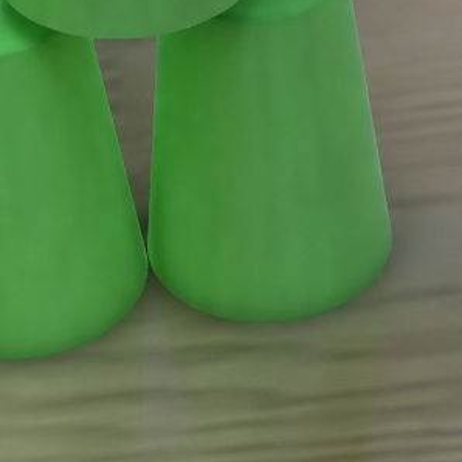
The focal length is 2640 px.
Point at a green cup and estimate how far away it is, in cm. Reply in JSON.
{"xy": [222, 205], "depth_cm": 62.3}
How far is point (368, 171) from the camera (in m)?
0.636
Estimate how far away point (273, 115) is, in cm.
60.7
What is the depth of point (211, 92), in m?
0.606
